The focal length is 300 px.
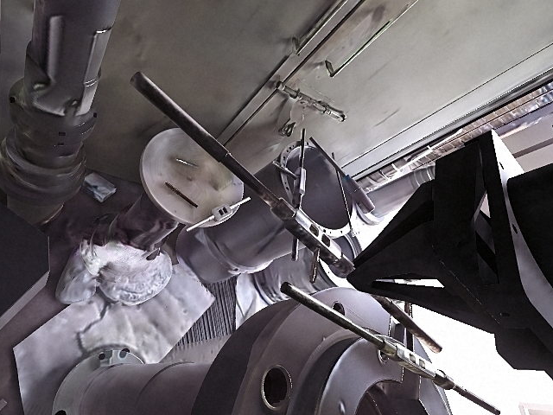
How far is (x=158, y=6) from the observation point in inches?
22.80

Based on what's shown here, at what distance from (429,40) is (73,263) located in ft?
3.776

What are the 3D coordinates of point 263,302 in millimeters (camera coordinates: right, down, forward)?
(-60, 430, 1345)

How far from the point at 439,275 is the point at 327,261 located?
0.071 meters

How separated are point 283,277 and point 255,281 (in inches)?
6.17

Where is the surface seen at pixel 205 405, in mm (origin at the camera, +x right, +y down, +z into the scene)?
(-53, 145, 215)

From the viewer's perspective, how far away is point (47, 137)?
0.518 meters

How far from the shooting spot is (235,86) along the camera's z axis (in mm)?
764

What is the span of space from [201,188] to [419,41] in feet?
1.903

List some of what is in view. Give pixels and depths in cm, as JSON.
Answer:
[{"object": "round-topped pedestal", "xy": [122, 247], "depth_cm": 82.8}, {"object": "grey shaft", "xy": [61, 60], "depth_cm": 40.3}, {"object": "long silver tap wrench", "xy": [296, 293], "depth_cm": 20.8}, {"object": "whitish rag", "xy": [73, 285], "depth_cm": 88.4}]

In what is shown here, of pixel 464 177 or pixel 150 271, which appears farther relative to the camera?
pixel 150 271

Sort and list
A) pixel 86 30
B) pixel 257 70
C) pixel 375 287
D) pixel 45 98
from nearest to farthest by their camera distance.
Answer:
pixel 375 287
pixel 86 30
pixel 45 98
pixel 257 70

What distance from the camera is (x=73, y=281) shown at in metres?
0.890

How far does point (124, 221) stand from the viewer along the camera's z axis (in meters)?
0.801

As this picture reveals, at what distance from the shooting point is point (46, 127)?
510 millimetres

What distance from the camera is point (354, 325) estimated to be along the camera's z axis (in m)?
0.233

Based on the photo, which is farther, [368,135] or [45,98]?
[368,135]

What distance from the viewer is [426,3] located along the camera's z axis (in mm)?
606
